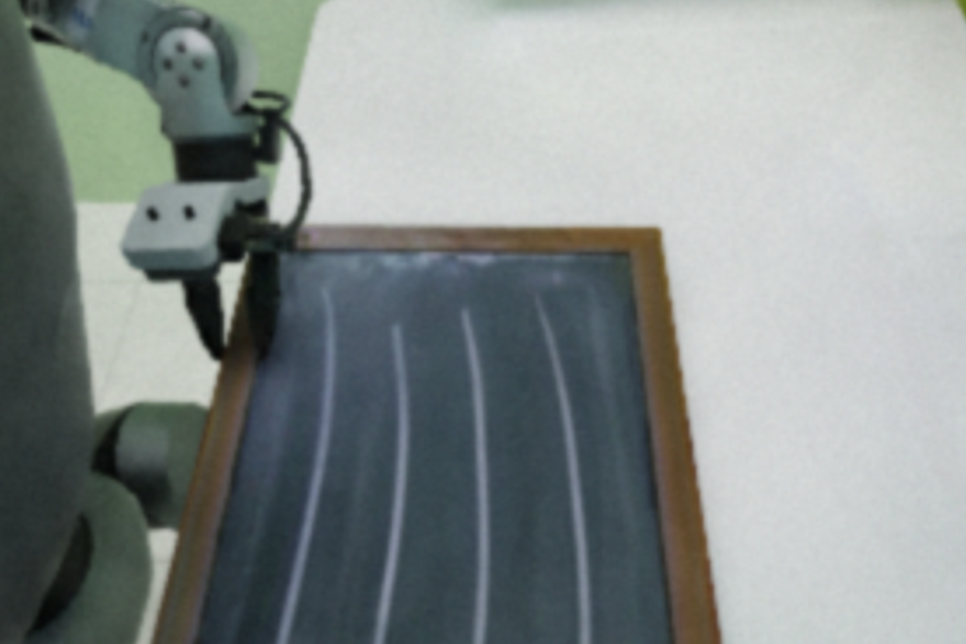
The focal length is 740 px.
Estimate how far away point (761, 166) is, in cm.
56.4
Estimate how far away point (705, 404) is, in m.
0.46
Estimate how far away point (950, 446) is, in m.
0.43
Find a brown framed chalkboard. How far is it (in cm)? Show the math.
Location: (432, 474)
Edge pixels: (182, 517), (710, 565)
Size in pixels = √((710 - 182)² + (565 - 517)²) = 530 px
Actual size ≈ 29.9 cm
Depth = focal length × actual size / size in pixels = 740 × 29.9 / 530 = 41.7 cm
